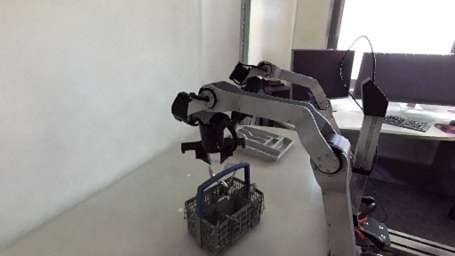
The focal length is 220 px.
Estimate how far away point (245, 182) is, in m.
0.782
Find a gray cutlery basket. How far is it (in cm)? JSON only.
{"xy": [207, 212], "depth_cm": 65.9}
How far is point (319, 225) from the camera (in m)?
0.761
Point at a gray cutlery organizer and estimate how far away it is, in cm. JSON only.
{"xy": [255, 140], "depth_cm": 142.2}
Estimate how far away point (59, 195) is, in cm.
79.3
